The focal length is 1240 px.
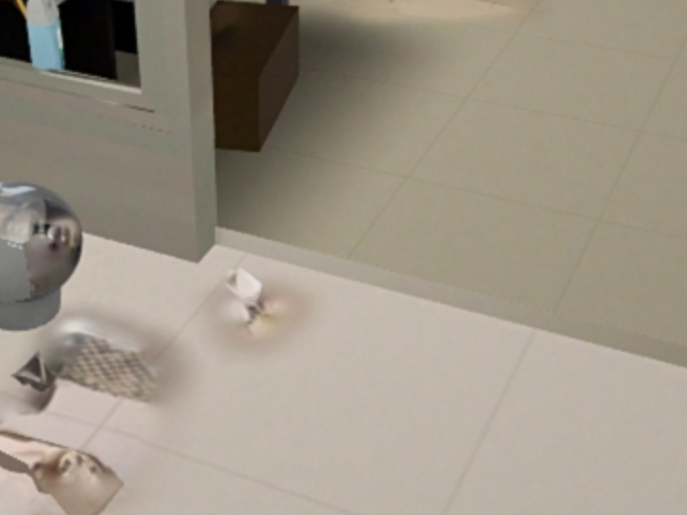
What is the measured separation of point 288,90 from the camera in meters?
3.02

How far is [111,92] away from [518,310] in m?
0.88

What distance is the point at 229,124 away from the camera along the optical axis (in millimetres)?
2771

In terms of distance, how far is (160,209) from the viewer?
8.121 feet

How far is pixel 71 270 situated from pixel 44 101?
0.40 m

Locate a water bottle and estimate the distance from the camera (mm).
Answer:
[52, 54], 2423 mm

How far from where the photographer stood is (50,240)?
2.21 metres

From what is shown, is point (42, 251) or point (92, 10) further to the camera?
point (92, 10)

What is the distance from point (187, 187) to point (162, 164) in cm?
6.6

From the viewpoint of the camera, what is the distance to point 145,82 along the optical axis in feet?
7.64

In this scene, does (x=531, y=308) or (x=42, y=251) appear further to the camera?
(x=531, y=308)

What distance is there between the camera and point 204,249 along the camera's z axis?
2528mm

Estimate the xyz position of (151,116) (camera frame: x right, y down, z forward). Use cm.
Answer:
(-36.9, -27.2, 236.0)

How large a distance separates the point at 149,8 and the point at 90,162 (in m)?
0.40

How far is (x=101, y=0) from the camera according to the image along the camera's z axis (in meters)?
2.67

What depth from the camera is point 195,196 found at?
2425mm

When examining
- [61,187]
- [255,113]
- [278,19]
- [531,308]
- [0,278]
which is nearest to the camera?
[0,278]

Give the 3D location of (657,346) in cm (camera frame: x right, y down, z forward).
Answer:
(55.5, 15.9, 228.5)
